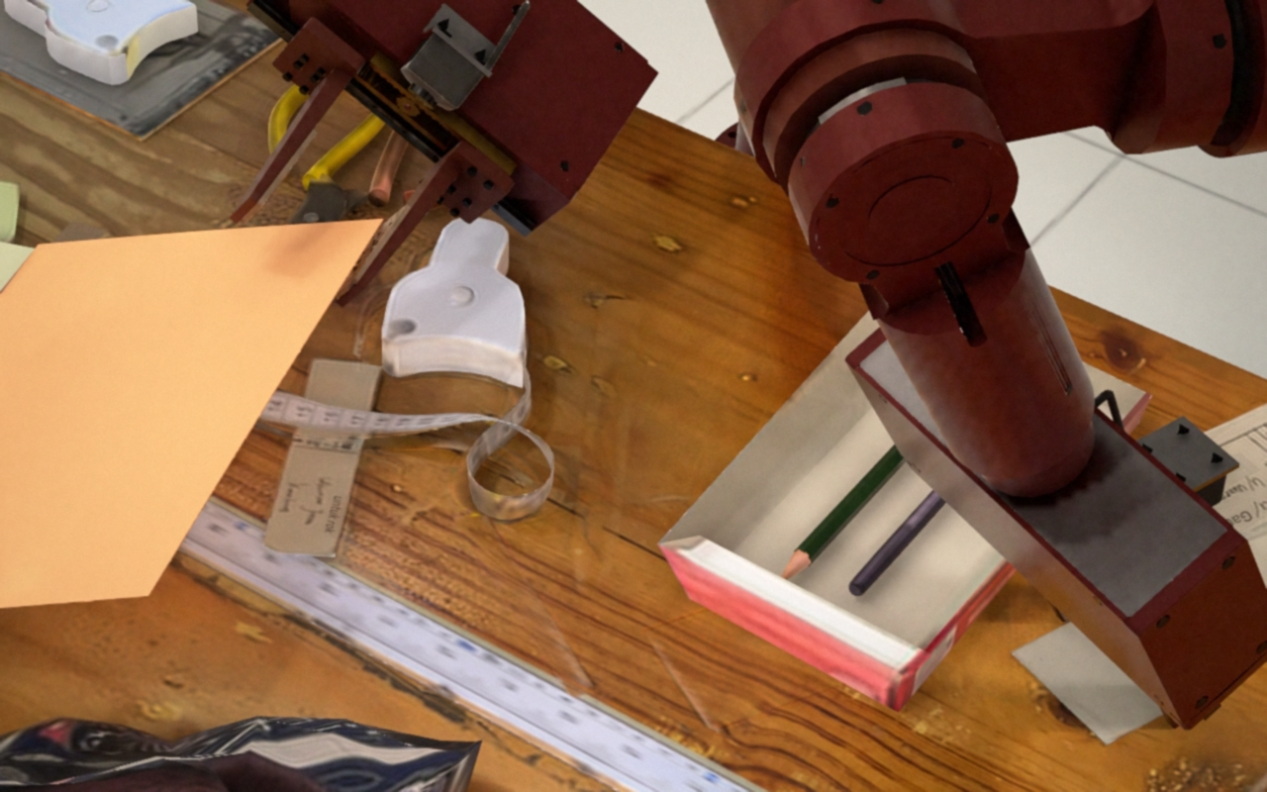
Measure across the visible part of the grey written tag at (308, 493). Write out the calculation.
Physical span ~ 2.8 cm
Endpoints: (278, 486), (348, 503)
Apparent span = sqrt((348 - 278)**2 + (503 - 486)**2) = 72 px
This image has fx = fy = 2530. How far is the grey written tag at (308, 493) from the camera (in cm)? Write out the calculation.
Depth = focal length * physical span / apparent span = 2530 * 2.8 / 72 = 98.4 cm
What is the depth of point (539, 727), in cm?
85.5
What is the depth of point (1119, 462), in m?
0.758
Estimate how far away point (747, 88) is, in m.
0.670
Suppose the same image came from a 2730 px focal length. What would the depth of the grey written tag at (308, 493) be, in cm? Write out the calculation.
Depth = focal length * physical span / apparent span = 2730 * 2.8 / 72 = 106.2 cm
